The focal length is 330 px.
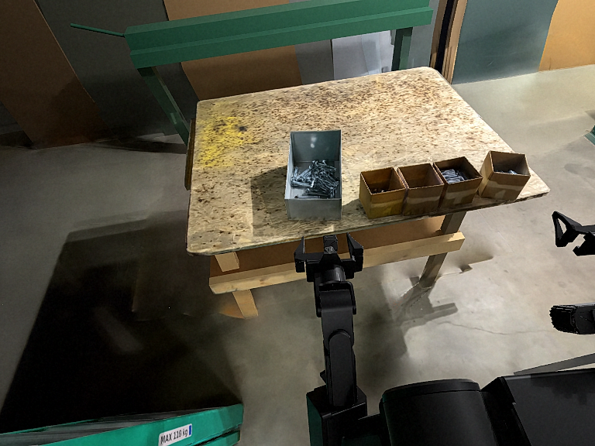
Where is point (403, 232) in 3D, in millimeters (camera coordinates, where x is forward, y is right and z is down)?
(1508, 490, 45)

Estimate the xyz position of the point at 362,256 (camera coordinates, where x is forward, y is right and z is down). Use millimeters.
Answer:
(691, 137, 71)

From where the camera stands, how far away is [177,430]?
900 mm

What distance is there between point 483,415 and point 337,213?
72.2 cm

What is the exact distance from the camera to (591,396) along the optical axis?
0.357 m

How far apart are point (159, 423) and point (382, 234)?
3.642 feet

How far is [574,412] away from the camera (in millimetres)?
348

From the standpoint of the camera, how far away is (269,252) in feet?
4.907

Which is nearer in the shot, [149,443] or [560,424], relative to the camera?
[560,424]

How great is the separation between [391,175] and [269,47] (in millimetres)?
1670

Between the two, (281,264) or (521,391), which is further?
(281,264)

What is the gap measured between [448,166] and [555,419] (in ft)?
2.802

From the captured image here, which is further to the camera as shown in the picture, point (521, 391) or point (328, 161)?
point (328, 161)

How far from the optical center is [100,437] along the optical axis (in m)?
0.614

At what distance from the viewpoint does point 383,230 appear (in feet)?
5.006

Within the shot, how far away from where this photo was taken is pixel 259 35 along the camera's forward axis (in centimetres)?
219.8

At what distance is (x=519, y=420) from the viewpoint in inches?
13.74
